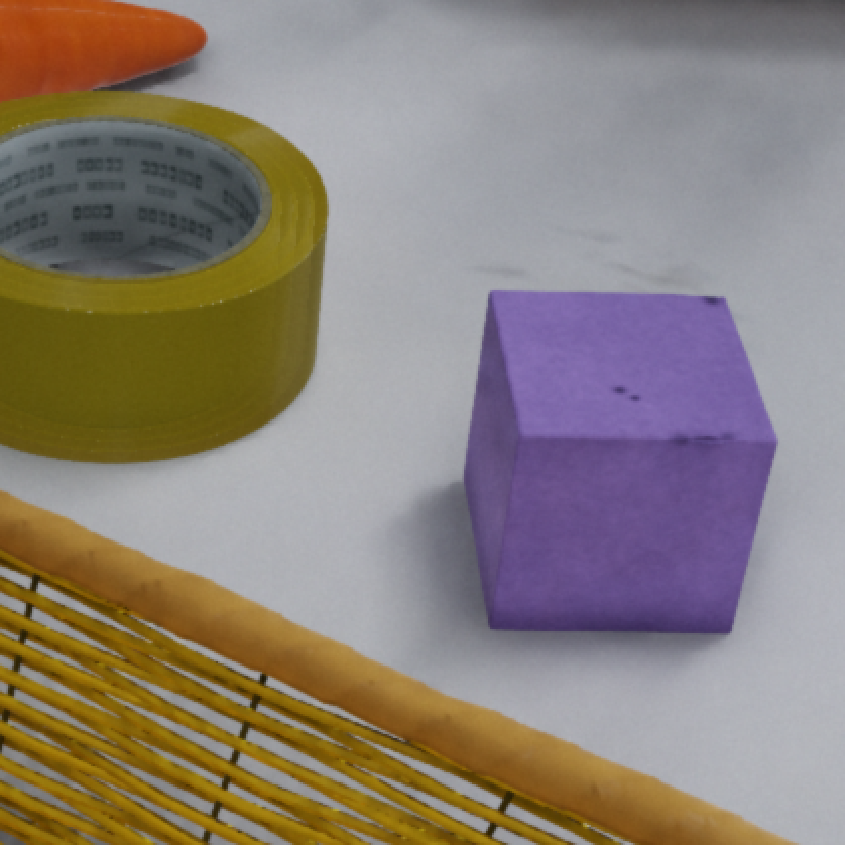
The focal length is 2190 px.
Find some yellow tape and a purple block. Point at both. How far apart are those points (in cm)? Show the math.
Yellow tape: pixel (23, 170), depth ≈ 59.4 cm
Purple block: pixel (567, 487), depth ≈ 48.8 cm
Gap in the image plane ≈ 16.1 cm
Depth gap = 59.4 - 48.8 = 10.6 cm
Total distance = √(gap in the image plane² + depth gap²) = √(16.1² + 10.6²) = 19.3 cm
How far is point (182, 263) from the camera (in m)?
0.620
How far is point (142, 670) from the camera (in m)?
0.417
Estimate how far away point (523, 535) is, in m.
0.495
